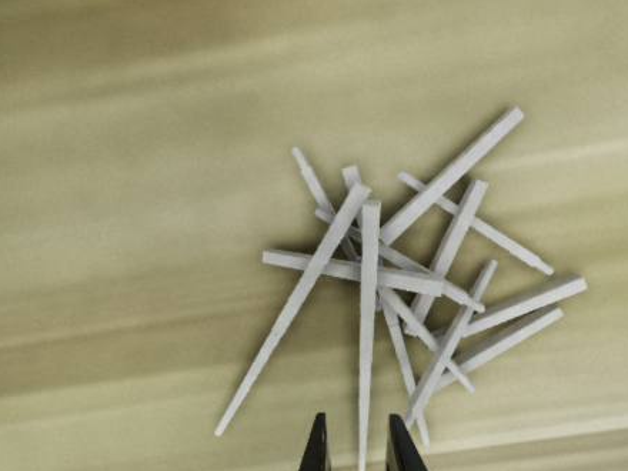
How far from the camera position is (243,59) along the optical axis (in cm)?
11.8

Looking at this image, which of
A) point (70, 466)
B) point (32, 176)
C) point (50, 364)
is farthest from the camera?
point (70, 466)

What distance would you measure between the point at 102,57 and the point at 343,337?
181 mm

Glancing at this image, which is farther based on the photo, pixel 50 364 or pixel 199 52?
pixel 50 364

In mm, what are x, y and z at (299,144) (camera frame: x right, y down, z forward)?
(-5, -46, 127)

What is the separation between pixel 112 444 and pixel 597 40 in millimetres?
336

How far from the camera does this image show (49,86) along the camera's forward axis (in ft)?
0.430

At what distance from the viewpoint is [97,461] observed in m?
0.198

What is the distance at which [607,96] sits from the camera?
104 millimetres

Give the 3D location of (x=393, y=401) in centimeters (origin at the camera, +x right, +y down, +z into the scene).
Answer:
(4.9, 9.2, 16.6)

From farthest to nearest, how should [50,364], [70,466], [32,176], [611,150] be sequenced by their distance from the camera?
[70,466]
[50,364]
[32,176]
[611,150]

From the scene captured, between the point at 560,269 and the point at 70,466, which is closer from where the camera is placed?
the point at 560,269

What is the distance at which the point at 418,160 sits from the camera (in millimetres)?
123

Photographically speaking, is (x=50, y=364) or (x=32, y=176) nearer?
(x=32, y=176)

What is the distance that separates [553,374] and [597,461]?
0.069m

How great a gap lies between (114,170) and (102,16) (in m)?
0.069

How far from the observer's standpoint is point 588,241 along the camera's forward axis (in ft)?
0.411

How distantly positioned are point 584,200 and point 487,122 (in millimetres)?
65

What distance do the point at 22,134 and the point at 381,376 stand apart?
0.221 metres

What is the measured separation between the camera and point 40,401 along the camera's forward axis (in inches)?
7.40

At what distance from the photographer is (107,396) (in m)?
0.183

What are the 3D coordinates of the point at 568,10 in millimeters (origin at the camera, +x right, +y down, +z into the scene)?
(115, -101, 95)

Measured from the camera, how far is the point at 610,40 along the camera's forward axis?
97mm
